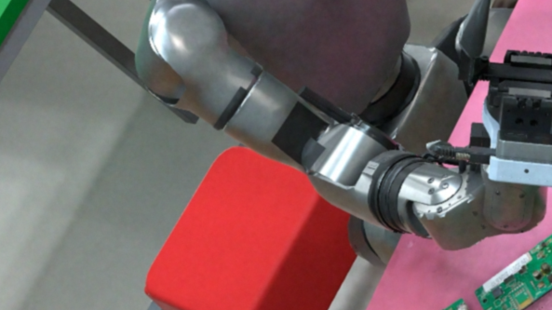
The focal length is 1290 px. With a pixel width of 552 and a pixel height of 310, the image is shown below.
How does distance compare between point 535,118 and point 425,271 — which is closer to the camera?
point 535,118

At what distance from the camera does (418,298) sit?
1168 mm

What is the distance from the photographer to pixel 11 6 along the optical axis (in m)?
2.086

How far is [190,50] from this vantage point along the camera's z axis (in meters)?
1.096

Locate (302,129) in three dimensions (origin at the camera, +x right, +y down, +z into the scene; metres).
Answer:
(0.023, -0.022, 1.124)

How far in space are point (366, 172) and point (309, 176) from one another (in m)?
0.069

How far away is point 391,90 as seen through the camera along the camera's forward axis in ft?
4.464

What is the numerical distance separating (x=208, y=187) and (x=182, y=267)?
0.143 metres

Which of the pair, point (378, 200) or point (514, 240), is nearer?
point (378, 200)

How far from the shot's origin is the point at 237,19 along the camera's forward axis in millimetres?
1142

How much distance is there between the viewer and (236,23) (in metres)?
1.145

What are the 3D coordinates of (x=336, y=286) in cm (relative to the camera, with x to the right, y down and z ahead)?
(8.9, 19.3, 190.2)

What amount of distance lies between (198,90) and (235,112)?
0.037 metres

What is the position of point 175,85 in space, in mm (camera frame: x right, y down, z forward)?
(-87, -61, 1123)

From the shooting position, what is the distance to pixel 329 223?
1884 mm

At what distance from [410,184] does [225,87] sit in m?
0.187

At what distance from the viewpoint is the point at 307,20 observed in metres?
1.183

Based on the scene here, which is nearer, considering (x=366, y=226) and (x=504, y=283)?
(x=504, y=283)

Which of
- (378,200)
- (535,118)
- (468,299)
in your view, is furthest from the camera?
(468,299)

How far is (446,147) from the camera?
0.898m

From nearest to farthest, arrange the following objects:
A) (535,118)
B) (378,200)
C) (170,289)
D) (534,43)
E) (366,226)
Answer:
(535,118) < (378,200) < (534,43) < (366,226) < (170,289)

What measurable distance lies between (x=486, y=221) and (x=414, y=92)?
40.4cm

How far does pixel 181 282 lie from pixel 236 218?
0.421ft
